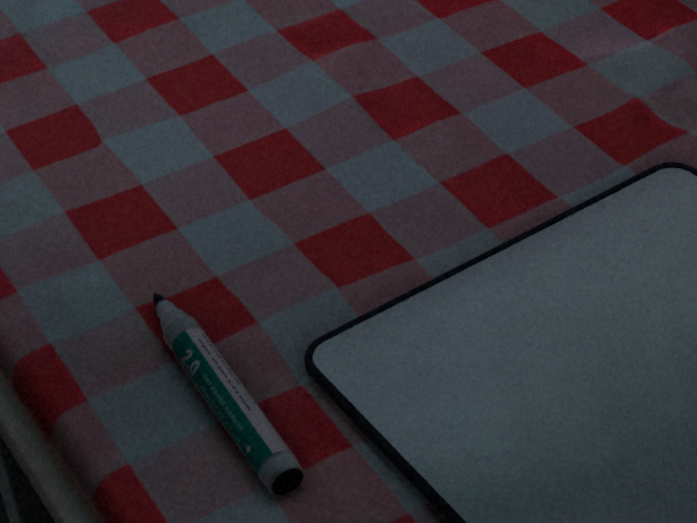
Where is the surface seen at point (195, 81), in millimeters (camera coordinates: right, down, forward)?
(-83, -98, 791)

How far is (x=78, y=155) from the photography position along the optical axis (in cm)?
74.6

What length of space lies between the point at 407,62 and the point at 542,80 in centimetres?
7.4

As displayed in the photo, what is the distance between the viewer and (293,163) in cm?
73.5

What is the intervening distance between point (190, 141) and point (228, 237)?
0.266 ft

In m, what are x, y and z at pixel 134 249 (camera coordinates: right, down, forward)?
(-0.101, -0.006, 0.689)

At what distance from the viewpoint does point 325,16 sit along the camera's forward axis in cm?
83.0

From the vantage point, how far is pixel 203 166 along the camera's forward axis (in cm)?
73.5

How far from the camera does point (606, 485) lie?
0.567 meters

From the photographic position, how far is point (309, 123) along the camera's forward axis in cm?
75.8

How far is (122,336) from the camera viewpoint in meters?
0.643

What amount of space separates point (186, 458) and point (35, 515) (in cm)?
48.0

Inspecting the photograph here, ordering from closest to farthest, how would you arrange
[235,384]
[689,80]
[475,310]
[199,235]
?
[235,384]
[475,310]
[199,235]
[689,80]

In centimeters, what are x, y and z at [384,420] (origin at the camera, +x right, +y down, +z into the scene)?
(1.5, 6.5, 59.6)

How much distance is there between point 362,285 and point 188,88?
0.615ft

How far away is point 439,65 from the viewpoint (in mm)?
794

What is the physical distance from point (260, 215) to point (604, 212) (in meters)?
0.164

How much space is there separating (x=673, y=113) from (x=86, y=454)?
1.160ft

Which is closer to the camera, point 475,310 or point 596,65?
point 475,310

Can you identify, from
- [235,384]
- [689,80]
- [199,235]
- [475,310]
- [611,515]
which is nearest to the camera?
[611,515]

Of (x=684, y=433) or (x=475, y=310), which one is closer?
(x=684, y=433)

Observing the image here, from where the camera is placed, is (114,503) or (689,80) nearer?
(114,503)

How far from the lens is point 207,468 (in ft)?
1.923
